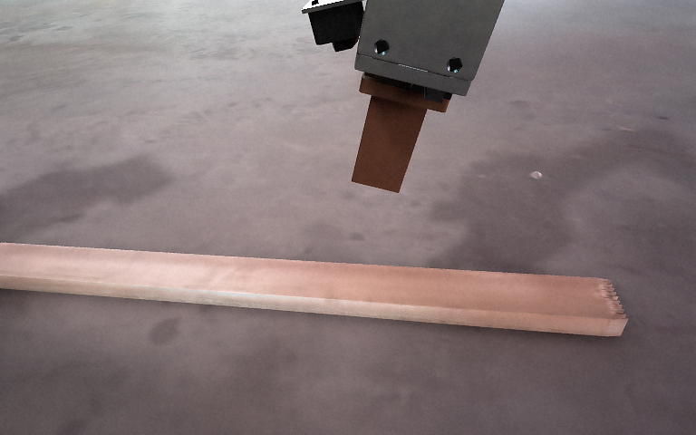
[request] Find the distance between the surface at [185, 410] and the camera.
[reply] about 11 inches
[request] Find the distance between the surface at [578, 391] and the camera.
[reply] about 10 inches
[request] Find the distance between the surface at [343, 139] and the camera.
[reply] about 22 inches
[request] Find the distance between the surface at [351, 313] and the camera.
[reply] about 13 inches
